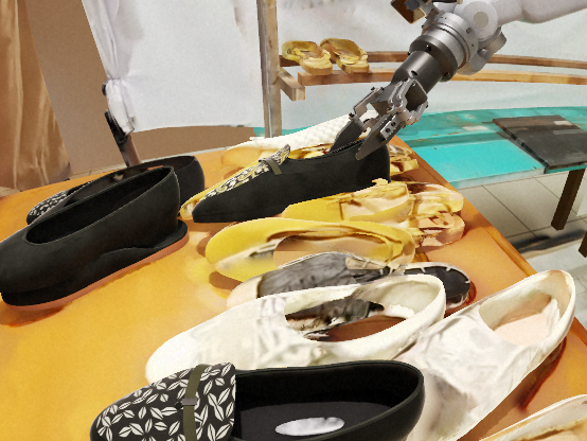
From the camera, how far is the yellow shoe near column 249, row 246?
0.407 metres
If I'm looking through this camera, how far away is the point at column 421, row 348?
0.302 metres
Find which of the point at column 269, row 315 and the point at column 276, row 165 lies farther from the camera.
the point at column 276, row 165
